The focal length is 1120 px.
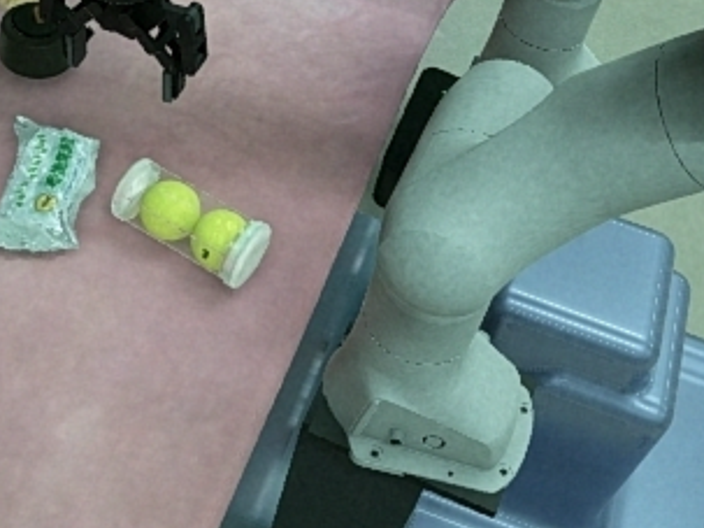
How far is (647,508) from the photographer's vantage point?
1565mm

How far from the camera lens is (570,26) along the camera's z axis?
1316mm

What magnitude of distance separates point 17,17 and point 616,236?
767 millimetres

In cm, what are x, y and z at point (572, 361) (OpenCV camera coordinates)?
(25.1, 11.1, 127.7)

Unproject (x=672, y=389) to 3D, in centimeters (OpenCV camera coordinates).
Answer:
(37.5, 14.7, 131.4)

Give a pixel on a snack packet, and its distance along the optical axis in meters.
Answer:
(63, 168), 1.232 meters

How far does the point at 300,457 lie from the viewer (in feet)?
3.917

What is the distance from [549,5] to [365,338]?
0.491 meters

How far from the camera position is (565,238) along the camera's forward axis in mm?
840

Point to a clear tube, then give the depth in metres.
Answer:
(149,194), 1.195 metres

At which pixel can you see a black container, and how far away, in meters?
(26, 56), 1.328 meters

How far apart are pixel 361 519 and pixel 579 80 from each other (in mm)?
624

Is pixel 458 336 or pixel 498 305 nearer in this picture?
pixel 458 336

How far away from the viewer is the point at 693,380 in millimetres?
1715

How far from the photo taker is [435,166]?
2.788 ft

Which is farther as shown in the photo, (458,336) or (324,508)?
(324,508)

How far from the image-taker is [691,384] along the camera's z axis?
1.710m

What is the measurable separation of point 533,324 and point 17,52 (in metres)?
0.688

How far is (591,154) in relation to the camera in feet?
2.569
